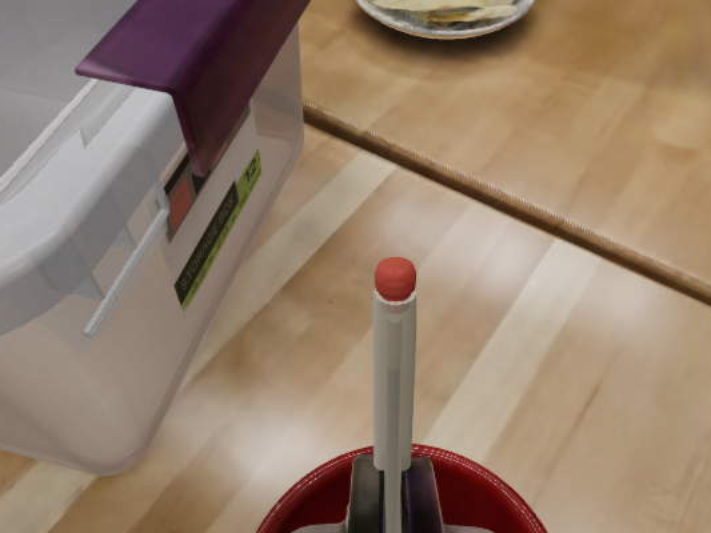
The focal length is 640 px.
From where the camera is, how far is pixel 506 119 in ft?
1.359

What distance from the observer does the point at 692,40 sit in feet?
1.529

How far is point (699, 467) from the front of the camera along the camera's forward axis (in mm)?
267

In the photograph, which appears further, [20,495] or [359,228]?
[359,228]

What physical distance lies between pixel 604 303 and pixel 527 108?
0.159m

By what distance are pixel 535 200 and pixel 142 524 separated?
26.1cm

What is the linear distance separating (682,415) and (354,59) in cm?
31.6

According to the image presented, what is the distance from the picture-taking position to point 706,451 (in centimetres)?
27.1

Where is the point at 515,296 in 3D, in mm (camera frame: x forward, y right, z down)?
(326, 82, 15)

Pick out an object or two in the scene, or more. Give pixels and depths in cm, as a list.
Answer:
- potato chip (508,9): 45.7 cm
- pen (394,435): 13.0 cm

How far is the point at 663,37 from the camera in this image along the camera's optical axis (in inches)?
18.47

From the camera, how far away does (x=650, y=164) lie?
38.4 cm

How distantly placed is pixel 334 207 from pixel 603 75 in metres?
0.224

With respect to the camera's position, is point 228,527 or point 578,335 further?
point 578,335

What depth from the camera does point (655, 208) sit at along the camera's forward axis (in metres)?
0.362

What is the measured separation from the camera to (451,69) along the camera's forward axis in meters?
0.449

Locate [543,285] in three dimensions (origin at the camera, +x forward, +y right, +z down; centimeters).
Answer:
(32.9, 9.8, 1.0)

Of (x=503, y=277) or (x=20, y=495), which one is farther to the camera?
(x=503, y=277)
